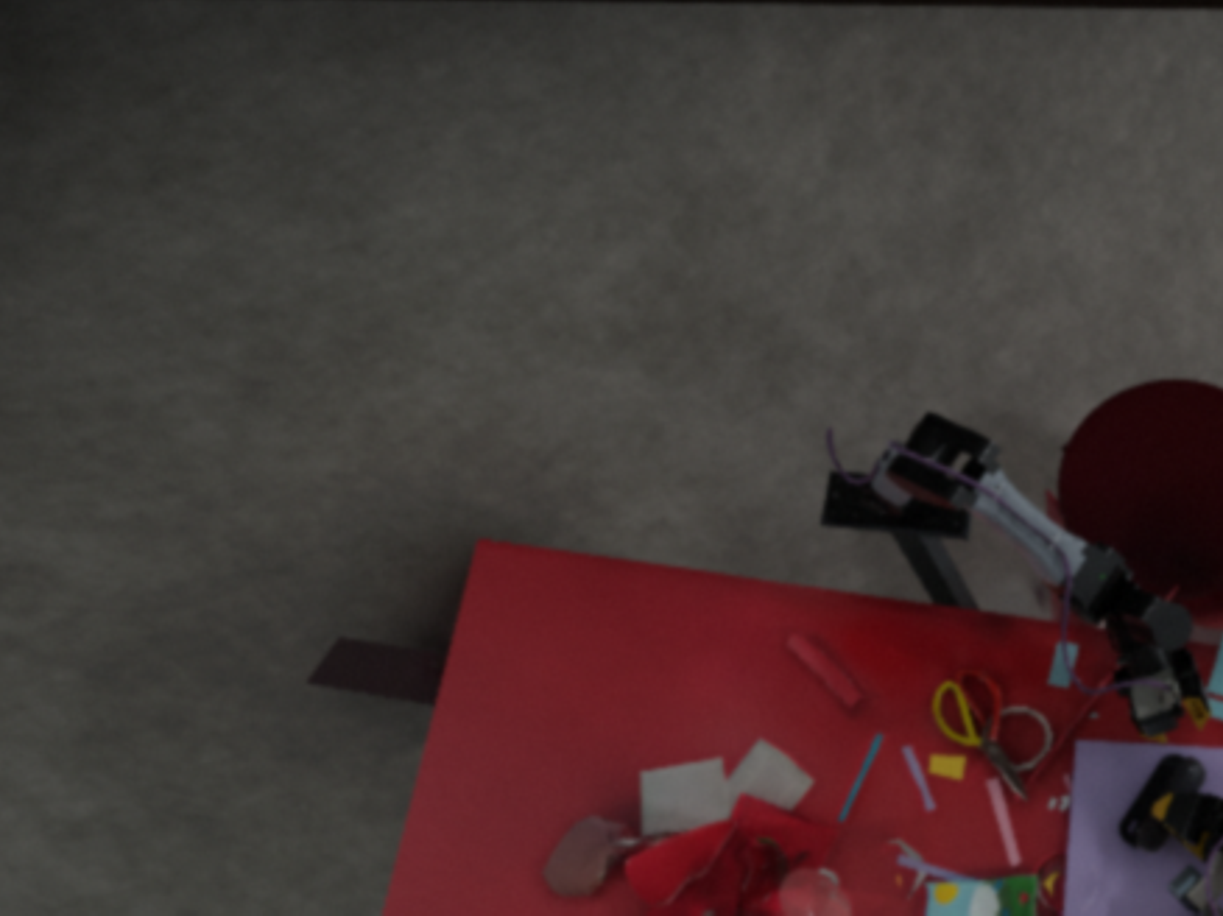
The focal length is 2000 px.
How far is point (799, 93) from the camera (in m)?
4.032
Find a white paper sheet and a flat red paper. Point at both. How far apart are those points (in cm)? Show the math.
White paper sheet: at (685, 786), depth ≈ 274.0 cm
Flat red paper: at (769, 822), depth ≈ 267.8 cm
Difference across the image ≈ 11.8 cm
Depth difference = 274.0 - 267.8 = 6.2 cm
Total distance = √(difference across the image² + depth difference²) = √(11.8² + 6.2²) = 13.3 cm
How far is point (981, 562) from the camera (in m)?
3.520
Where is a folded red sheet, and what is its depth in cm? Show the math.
Pixel: (719, 855)
Edges: (639, 898), (778, 848)
Span in the image = √((778 - 639)² + (898 - 848)²) = 148 px
True span ≈ 19.5 cm
Depth = focal length × true span / span in the image = 2000 × 19.5 / 148 = 263.5 cm
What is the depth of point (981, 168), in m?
3.844
